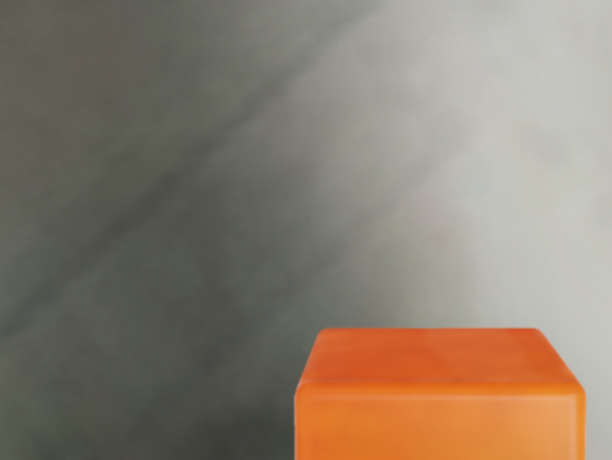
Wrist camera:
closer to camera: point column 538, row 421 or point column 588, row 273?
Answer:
point column 538, row 421
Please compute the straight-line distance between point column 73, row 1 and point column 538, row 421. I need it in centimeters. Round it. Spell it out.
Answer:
fifteen centimetres
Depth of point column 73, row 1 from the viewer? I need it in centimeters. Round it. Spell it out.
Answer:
twenty centimetres
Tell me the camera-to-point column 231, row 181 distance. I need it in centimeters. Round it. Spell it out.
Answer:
twenty centimetres
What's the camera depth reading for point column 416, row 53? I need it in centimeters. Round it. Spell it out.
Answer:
twenty centimetres
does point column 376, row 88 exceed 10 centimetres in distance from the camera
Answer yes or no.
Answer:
yes
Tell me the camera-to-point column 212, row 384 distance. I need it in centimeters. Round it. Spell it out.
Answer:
twenty-one centimetres
